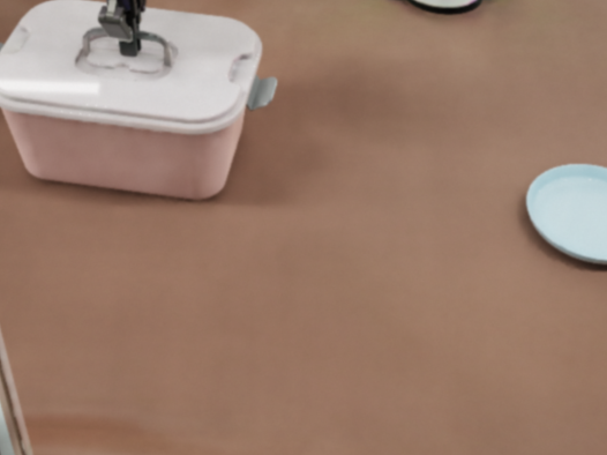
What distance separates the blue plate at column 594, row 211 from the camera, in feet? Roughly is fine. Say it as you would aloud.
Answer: four feet
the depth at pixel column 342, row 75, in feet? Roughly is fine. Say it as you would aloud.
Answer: five feet
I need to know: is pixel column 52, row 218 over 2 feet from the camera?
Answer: yep
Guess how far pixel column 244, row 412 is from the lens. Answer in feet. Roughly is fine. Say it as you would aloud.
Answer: four feet
